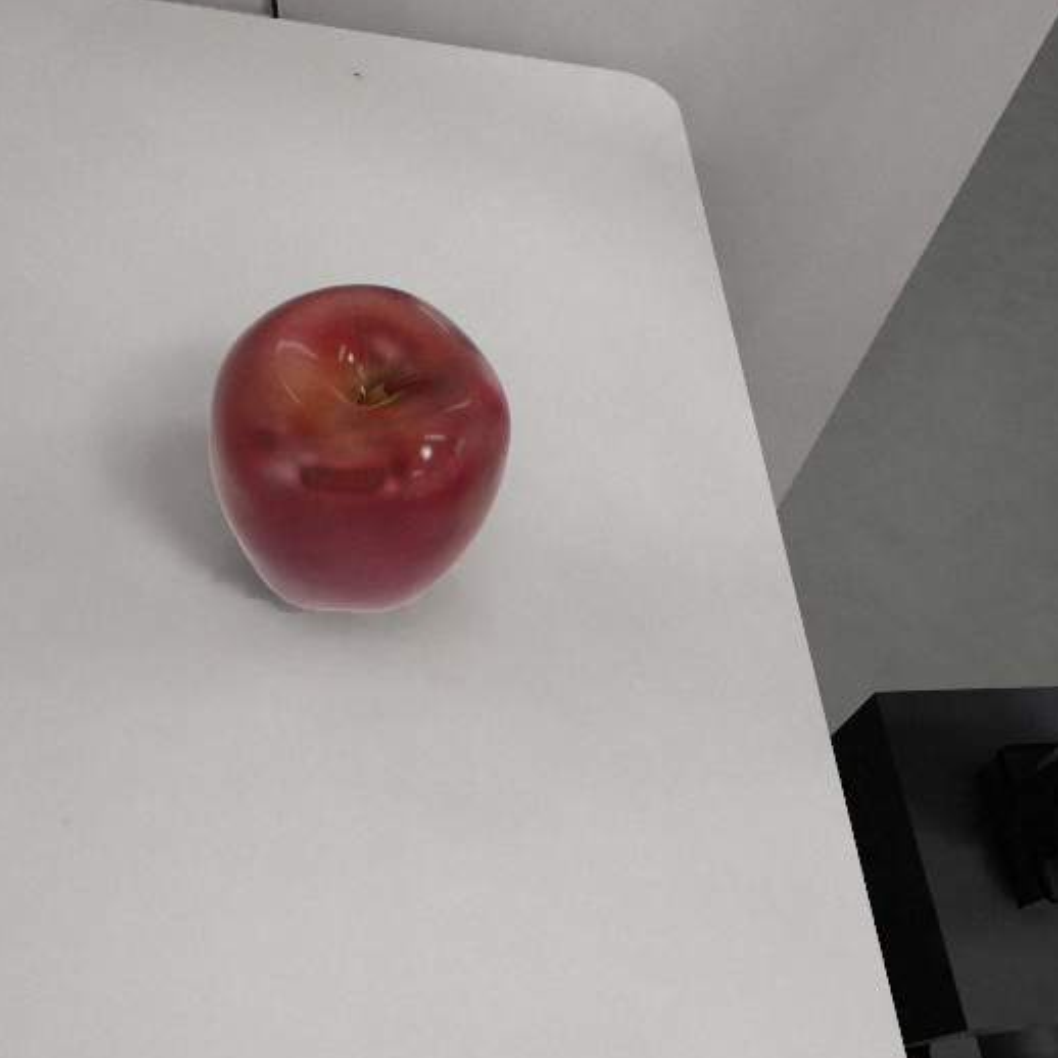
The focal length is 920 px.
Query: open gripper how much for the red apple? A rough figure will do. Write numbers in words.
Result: seven centimetres
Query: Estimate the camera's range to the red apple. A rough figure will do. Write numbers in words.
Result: twenty centimetres
